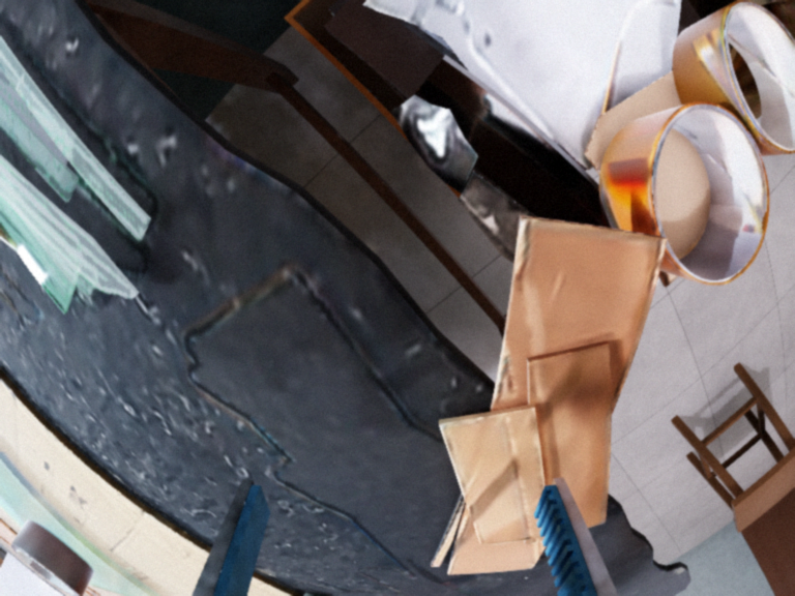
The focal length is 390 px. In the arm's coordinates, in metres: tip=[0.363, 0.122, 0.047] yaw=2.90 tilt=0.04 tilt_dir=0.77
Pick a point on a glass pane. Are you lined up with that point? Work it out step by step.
Glass pane: pixel (30, 508)
Spot straight below the gripper: (405, 406)
Error right in the picture: about -0.366 m
Error up in the picture: about -0.174 m
Picture right, in the arm's axes = (cos(yaw), sin(yaw)) = (cos(2.90), sin(2.90)) = (-0.971, 0.239)
Picture up, in the arm's axes = (-sin(yaw), cos(yaw)) = (-0.239, -0.971)
Move = error right * picture right + error up * picture up = -0.366 * (-0.971, 0.239) + (-0.174) * (-0.239, -0.971) = (0.397, 0.081) m
Target = tip + move = (0.363, 0.122) + (0.397, 0.081) = (0.760, 0.203) m
Distance to move = sqrt(0.397^2 + 0.081^2) = 0.405 m
Lined up (within 0.02 m)? 0.405 >= 0.02, so no
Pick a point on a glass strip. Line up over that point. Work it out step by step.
Glass strip: pixel (45, 112)
Spot straight below the gripper: (405, 406)
Error right in the picture: about -0.152 m
Error up in the picture: about 0.137 m
Picture right, in the arm's axes = (cos(yaw), sin(yaw)) = (cos(2.90), sin(2.90)) = (-0.971, 0.239)
Picture up, in the arm's axes = (-sin(yaw), cos(yaw)) = (-0.239, -0.971)
Move = error right * picture right + error up * picture up = -0.152 * (-0.971, 0.239) + 0.137 * (-0.239, -0.971) = (0.115, -0.169) m
Target = tip + move = (0.363, 0.122) + (0.115, -0.169) = (0.478, -0.047) m
Distance to move = sqrt(0.115^2 + (-0.169)^2) = 0.204 m
Already lined up (within 0.02 m)? 0.204 >= 0.02, so no
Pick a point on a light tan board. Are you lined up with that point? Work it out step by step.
Light tan board: pixel (510, 445)
Spot straight below the gripper: (405, 406)
Error right in the picture: about 0.046 m
Error up in the picture: about -0.016 m
Picture right, in the arm's axes = (cos(yaw), sin(yaw)) = (cos(2.90), sin(2.90)) = (-0.971, 0.239)
Picture up, in the arm's axes = (-sin(yaw), cos(yaw)) = (-0.239, -0.971)
Move = error right * picture right + error up * picture up = 0.046 * (-0.971, 0.239) + (-0.016) * (-0.239, -0.971) = (-0.041, 0.027) m
Target = tip + move = (0.363, 0.122) + (-0.041, 0.027) = (0.322, 0.149) m
Distance to move = sqrt((-0.041)^2 + 0.027^2) = 0.049 m
Lined up (within 0.02 m)? 0.049 >= 0.02, so no
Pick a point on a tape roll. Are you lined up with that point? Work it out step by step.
Tape roll: pixel (724, 157)
Spot straight below the gripper: (405, 406)
Error right in the picture: about 0.168 m
Error up in the picture: about 0.116 m
Picture right, in the arm's axes = (cos(yaw), sin(yaw)) = (cos(2.90), sin(2.90)) = (-0.971, 0.239)
Picture up, in the arm's axes = (-sin(yaw), cos(yaw)) = (-0.239, -0.971)
Move = error right * picture right + error up * picture up = 0.168 * (-0.971, 0.239) + 0.116 * (-0.239, -0.971) = (-0.191, -0.072) m
Target = tip + move = (0.363, 0.122) + (-0.191, -0.072) = (0.172, 0.050) m
Distance to move = sqrt((-0.191)^2 + (-0.072)^2) = 0.204 m
Lined up (within 0.02 m)? 0.204 >= 0.02, so no
